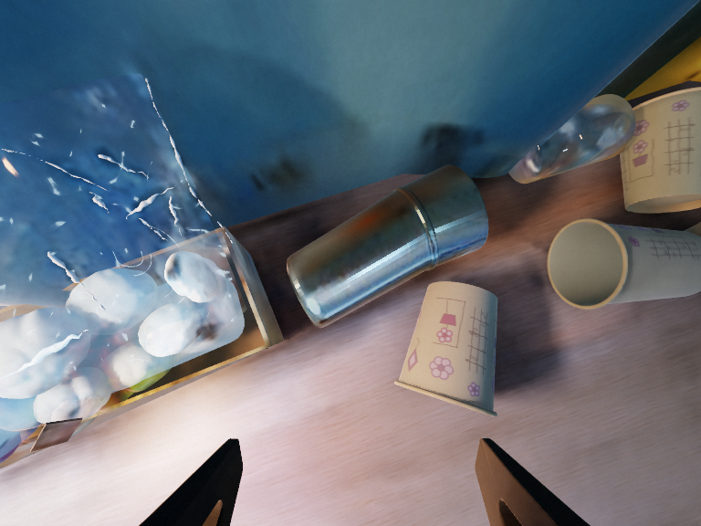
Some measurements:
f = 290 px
Of the shiny metal tumbler at (x=422, y=218) and the cream paper cup at (x=616, y=257), the shallower in depth is the shiny metal tumbler.
The distance from the camera to the clear glass at (x=608, y=114) is 23.8 centimetres.
The additional distance from the camera to the surface at (x=410, y=271), beyond the surface at (x=445, y=373), is 3.0 centimetres.
The estimated depth of the surface at (x=405, y=362) from the camera is 22.0 centimetres.
The surface at (x=560, y=519) sits 6.1 centimetres from the camera.
A straight line from the shiny metal tumbler at (x=422, y=218) to the clear glass at (x=608, y=114) would be 18.8 centimetres long.
